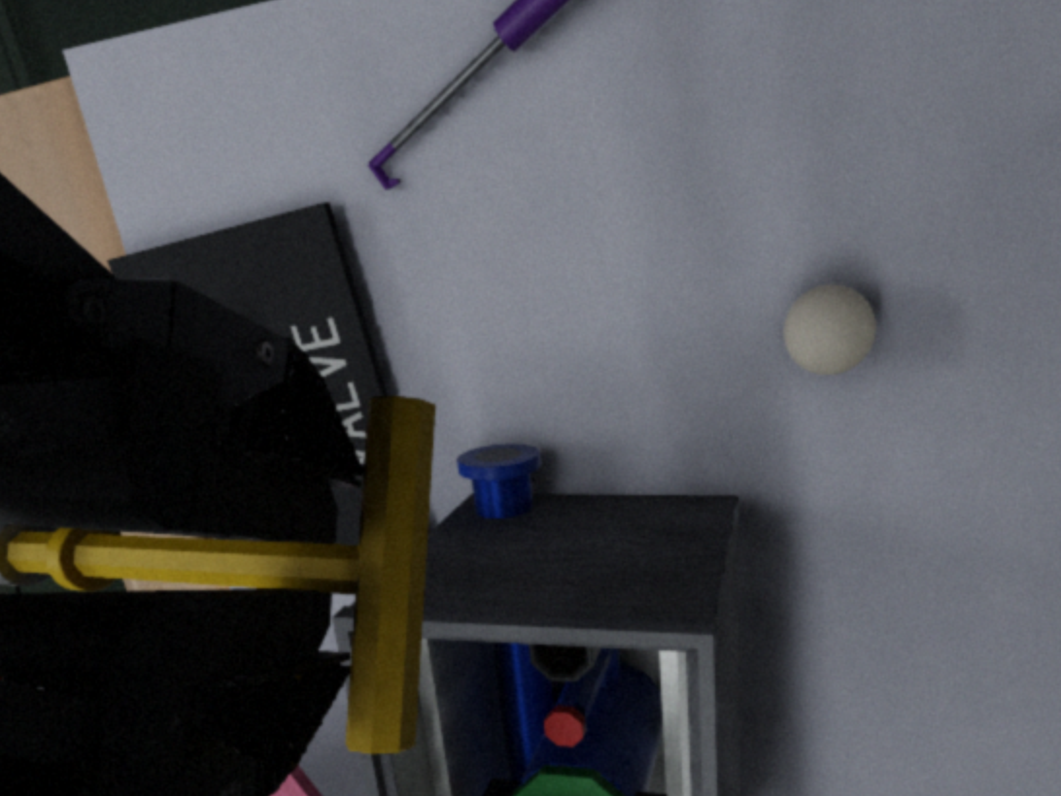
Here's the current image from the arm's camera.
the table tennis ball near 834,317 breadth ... 0.039 m
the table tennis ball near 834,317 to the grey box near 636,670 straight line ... 0.225 m
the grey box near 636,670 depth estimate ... 0.468 m
